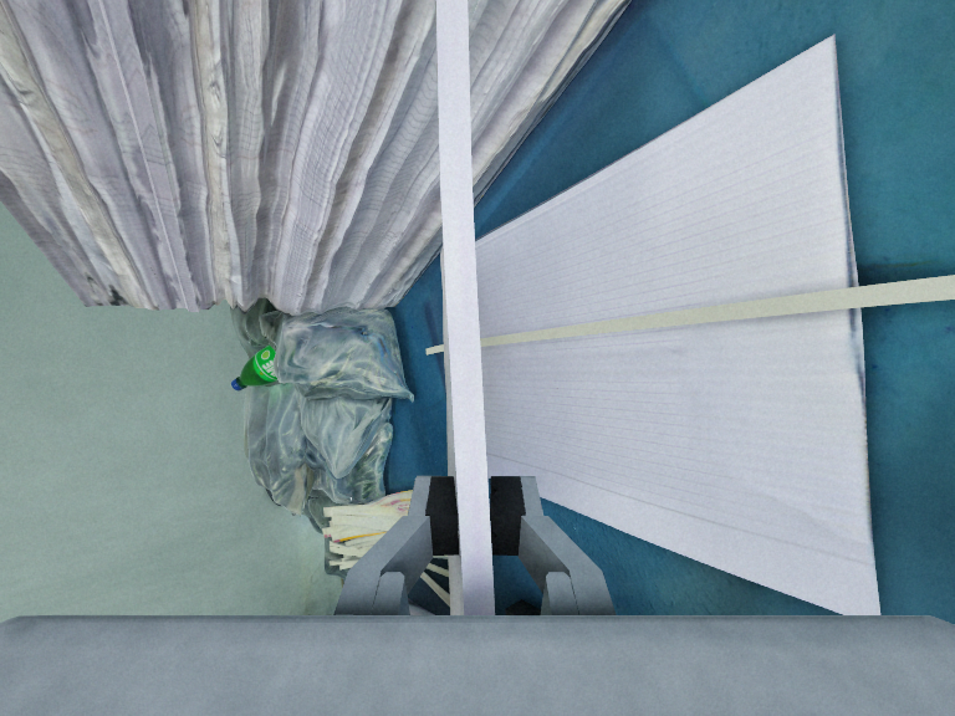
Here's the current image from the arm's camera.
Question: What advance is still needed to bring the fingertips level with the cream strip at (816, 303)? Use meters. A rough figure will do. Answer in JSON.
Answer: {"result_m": 0.09}

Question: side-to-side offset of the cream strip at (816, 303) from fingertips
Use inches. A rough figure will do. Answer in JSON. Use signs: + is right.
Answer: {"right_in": 7}

